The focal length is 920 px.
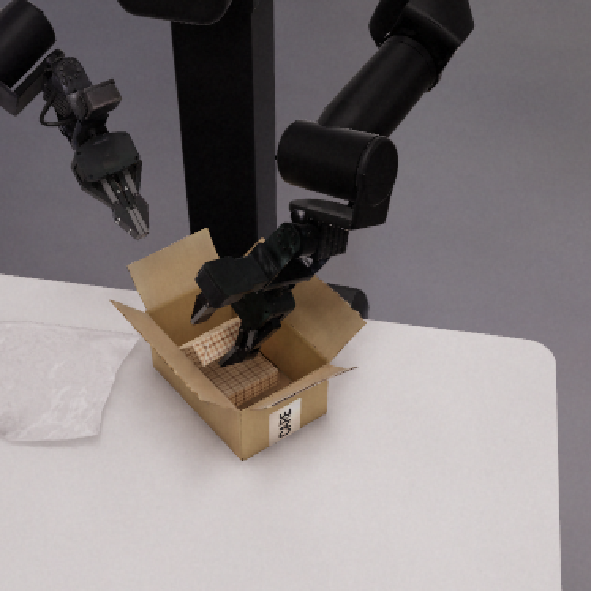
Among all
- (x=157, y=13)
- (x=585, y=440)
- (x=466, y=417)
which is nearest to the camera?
(x=466, y=417)

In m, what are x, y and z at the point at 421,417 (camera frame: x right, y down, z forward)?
(0.167, 0.162, 1.220)

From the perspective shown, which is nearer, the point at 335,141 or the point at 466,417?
the point at 335,141

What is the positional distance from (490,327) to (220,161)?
1074 mm

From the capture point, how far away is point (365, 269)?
2.771 m

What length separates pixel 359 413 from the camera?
1226 millimetres

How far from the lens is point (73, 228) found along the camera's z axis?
290.7 cm

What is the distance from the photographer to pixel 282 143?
1.041m

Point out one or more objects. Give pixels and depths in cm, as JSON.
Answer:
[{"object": "clear bubble wrap", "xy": [2, 384], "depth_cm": 125.3}]

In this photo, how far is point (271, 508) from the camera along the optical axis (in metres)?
1.107

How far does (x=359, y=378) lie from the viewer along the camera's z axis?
4.182 feet

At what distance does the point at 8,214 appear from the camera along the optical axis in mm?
2960

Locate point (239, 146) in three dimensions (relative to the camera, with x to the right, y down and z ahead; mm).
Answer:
(-107, -284, 1798)

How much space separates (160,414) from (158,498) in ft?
0.455

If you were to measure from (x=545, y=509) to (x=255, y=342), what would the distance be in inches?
16.08

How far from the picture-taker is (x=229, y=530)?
1.082 meters

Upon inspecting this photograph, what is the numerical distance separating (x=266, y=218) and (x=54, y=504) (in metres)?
1.009

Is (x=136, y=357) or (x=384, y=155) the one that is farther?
(x=136, y=357)
